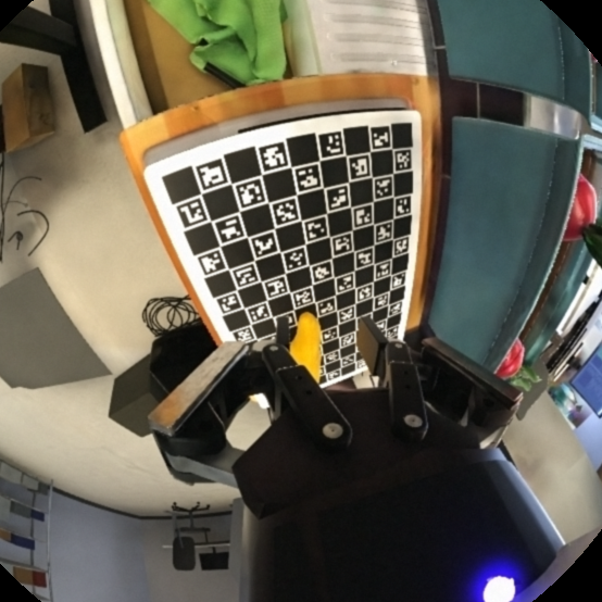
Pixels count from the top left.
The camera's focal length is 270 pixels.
1. Based on this photo, what's the distance between the cardboard box seen at (37, 128) and the spot at pixel (484, 300) in cm? Leave out the unit.
92.5
2. I'd like to know the distance between the spot at pixel (276, 358) and the spot at pixel (28, 321). Measure in cm. Leave out the unit.
127.4
3. Determine whether the spot at pixel (484, 300) or the spot at pixel (276, 358) is closer to the camera.
spot at pixel (276, 358)
